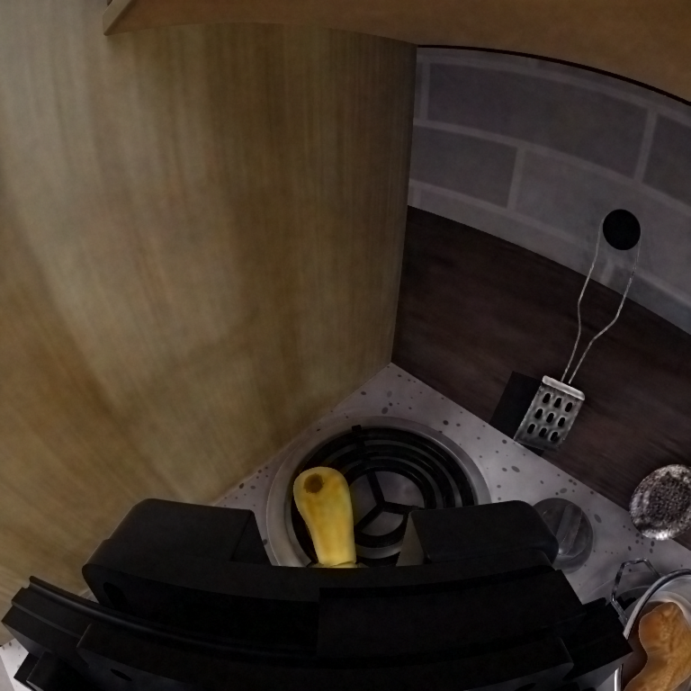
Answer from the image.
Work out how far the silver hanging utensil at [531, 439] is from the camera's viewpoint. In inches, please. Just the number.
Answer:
7.4
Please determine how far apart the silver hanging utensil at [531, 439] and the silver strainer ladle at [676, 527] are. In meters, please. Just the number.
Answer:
0.121
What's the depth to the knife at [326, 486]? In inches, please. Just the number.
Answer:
6.3
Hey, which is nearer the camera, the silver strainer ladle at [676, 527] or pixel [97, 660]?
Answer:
pixel [97, 660]
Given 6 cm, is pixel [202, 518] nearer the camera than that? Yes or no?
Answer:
yes
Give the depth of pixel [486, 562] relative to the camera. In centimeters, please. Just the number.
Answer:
3.4
